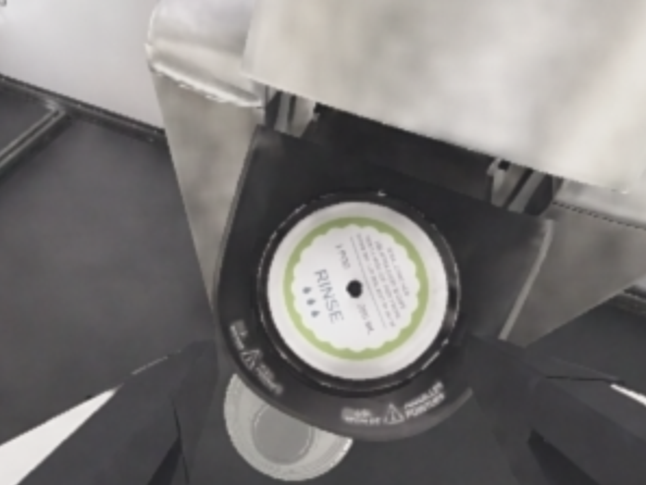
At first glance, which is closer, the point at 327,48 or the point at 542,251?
the point at 327,48

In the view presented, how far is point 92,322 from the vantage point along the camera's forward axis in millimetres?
380

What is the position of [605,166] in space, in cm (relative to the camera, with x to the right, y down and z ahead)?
(4.9, -1.3, 8.1)

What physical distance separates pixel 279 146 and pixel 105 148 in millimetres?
477

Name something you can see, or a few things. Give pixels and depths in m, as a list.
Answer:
- white coffee capsule (329, 320): 0.120 m

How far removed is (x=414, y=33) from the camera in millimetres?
73

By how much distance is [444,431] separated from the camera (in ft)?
1.250

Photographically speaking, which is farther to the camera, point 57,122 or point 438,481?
point 57,122

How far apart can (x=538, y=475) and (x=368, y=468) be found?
309 millimetres

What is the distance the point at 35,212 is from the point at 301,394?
1.504ft

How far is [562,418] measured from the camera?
72mm

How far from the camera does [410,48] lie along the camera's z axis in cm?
7.3

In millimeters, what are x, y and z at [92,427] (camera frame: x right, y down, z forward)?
(-32, 26, 54)

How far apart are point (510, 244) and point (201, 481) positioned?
1.005 feet

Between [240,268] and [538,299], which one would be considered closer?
[240,268]

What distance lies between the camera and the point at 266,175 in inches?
5.44

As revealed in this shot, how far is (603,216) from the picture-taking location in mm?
165

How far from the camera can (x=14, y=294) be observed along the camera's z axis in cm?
38.2
